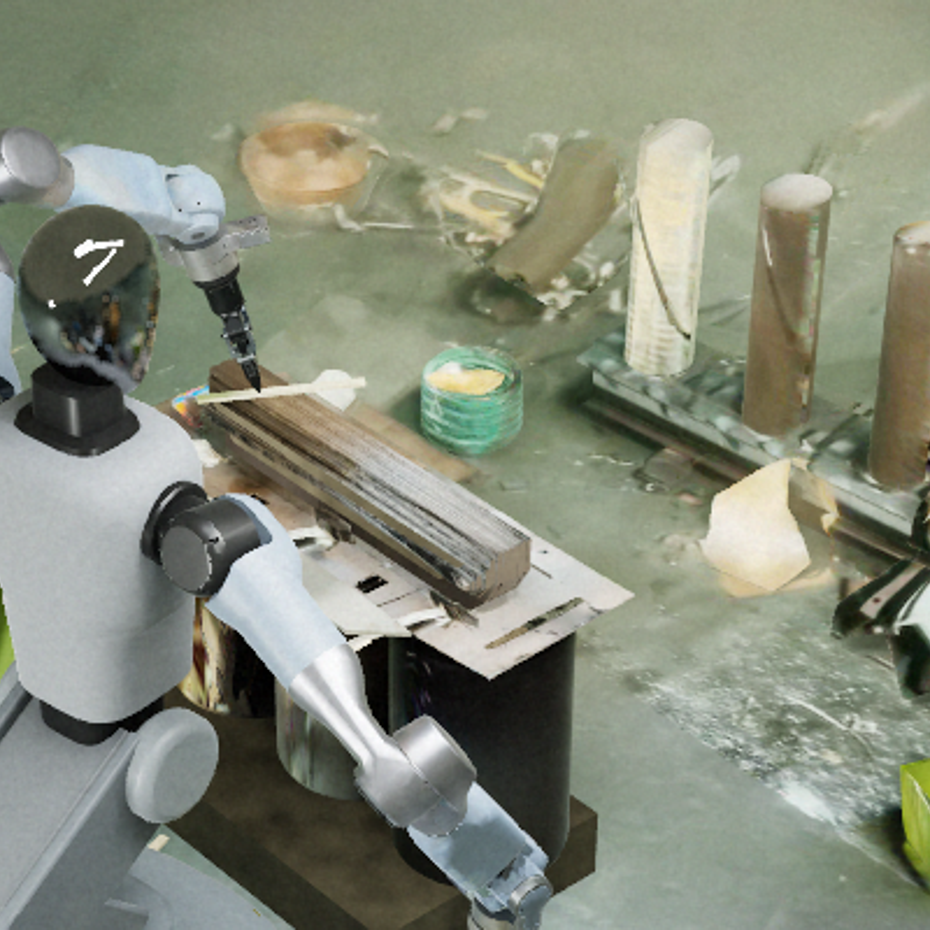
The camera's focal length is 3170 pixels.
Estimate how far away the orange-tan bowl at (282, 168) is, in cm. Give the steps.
Physical span ~ 26.8 cm
Opposite edges: (244, 173), (381, 173)
Span in pixels = 381 - 244 = 137 px
Distance = focal length * physical span / span in pixels = 3170 * 26.8 / 137 = 620.1 cm
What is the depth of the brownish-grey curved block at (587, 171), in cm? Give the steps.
Physical span ~ 19.4 cm
Opposite edges: (571, 223), (602, 128)
Span in pixels = sqrt((602 - 571)**2 + (223 - 128)**2) = 100 px
Distance = focal length * physical span / span in pixels = 3170 * 19.4 / 100 = 615.0 cm
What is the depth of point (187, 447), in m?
3.69
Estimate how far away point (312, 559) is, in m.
4.38
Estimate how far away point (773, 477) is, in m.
5.36
